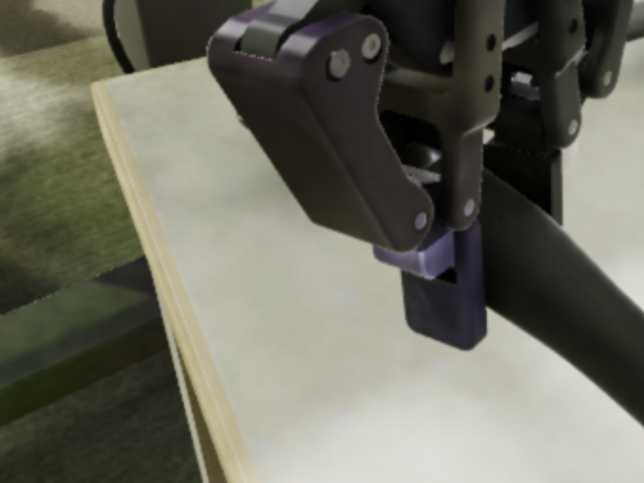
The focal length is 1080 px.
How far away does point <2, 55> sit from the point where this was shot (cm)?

151.8 cm.

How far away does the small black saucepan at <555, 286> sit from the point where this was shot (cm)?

26.3 cm.

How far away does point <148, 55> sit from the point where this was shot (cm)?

80.9 cm.

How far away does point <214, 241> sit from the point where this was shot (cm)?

43.7 cm.

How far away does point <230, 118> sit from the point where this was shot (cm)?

50.7 cm.

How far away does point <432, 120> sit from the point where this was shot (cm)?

23.7 cm.

